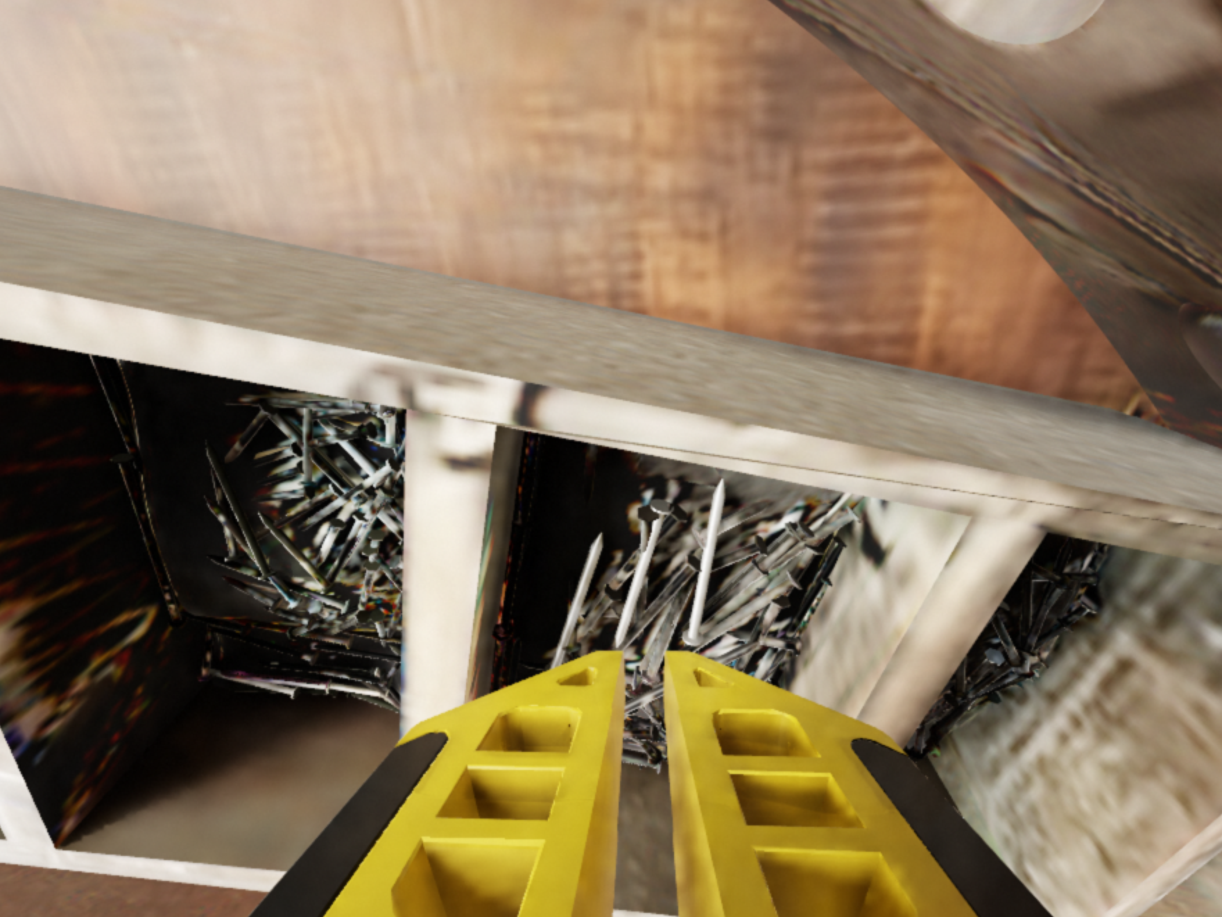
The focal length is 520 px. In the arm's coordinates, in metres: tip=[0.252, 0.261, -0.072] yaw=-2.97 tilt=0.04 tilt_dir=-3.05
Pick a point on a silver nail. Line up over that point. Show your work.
Silver nail: at (640, 576)
Spot straight below the gripper: (639, 586)
Offset right in the picture ≈ 0.001 m
Offset up in the picture ≈ 0.003 m
Picture right, in the arm's axes = (cos(yaw), sin(yaw)) = (cos(-2.97), sin(-2.97)) = (-0.985, -0.171)
Picture up, in the arm's axes = (-sin(yaw), cos(yaw)) = (0.171, -0.985)
Move = offset right × picture right + offset up × picture up = 0.001 × (-0.985, -0.171) + 0.003 × (0.171, -0.985) = (0.000, -0.003) m
Goal = tip + move = (0.252, 0.261) + (0.000, -0.003) = (0.252, 0.258) m
Length of the move = √(0.000² + (-0.003)²) = 0.003 m
Lined up before moving (within 0.02 m)? 0.003 < 0.02, so yes
